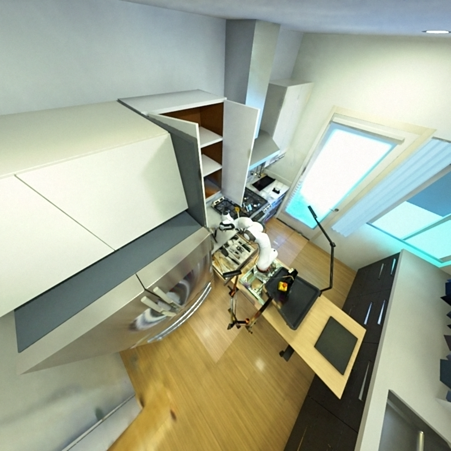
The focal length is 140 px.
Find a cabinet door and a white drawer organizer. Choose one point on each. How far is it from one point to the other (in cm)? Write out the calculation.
Cabinet door: pixel (234, 176), depth ≈ 134.0 cm
White drawer organizer: pixel (243, 258), depth ≈ 187.0 cm
Gap in the image plane ≈ 95.1 cm
Depth gap = 187.0 − 134.0 = 53.0 cm
Total distance = √(gap in the image plane² + depth gap²) = √(95.1² + 53.0²) = 108.9 cm
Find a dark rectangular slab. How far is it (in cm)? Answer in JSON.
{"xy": [340, 354], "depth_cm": 116.3}
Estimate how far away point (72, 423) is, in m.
0.975
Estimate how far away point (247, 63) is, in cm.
102.7
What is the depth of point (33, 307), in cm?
62.1
